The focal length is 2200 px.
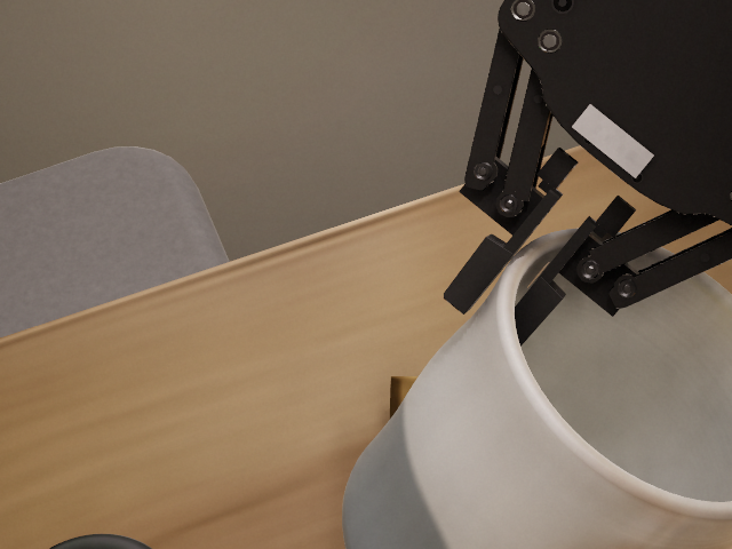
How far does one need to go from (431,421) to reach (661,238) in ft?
0.240

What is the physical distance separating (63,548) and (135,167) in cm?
108.2

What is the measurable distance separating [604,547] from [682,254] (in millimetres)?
75

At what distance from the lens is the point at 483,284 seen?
0.547 m

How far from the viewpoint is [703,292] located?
0.580 metres

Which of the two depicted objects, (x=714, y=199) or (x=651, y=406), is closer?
(x=714, y=199)

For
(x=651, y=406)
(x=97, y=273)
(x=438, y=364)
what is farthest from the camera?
(x=97, y=273)

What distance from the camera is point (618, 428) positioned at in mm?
614

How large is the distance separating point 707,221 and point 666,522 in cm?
7.6

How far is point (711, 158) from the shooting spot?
533 millimetres

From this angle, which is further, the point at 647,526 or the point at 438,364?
the point at 438,364

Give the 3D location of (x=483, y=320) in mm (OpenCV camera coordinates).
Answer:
(29, 11, 543)

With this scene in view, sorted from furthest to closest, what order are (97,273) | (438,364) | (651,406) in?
(97,273) → (651,406) → (438,364)

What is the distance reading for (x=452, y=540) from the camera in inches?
21.54

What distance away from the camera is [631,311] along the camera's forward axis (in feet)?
1.935

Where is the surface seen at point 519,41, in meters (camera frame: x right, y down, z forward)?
(0.038, -0.057, 0.538)

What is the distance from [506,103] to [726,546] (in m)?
0.123

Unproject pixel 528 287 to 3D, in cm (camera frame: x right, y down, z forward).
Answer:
(4.2, 0.3, 56.9)

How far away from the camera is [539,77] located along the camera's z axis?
53.8 cm

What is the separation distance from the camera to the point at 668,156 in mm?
535

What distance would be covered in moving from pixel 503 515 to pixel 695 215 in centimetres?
8.8

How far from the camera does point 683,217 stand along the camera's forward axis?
21.36 inches
